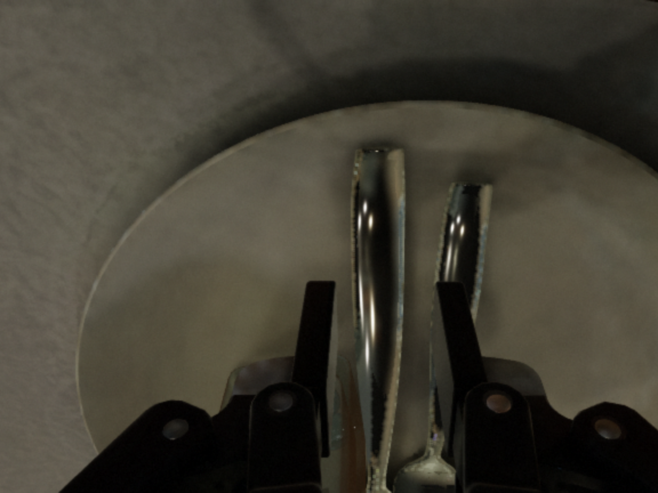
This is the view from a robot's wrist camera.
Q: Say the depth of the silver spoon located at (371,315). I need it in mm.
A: 190 mm
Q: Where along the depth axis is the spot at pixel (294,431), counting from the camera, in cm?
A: 10 cm
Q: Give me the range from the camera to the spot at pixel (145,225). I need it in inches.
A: 7 in
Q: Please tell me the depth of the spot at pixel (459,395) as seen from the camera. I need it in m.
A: 0.12 m
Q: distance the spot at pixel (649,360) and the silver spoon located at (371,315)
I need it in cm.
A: 11 cm
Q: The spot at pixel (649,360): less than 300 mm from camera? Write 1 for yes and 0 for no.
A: 1
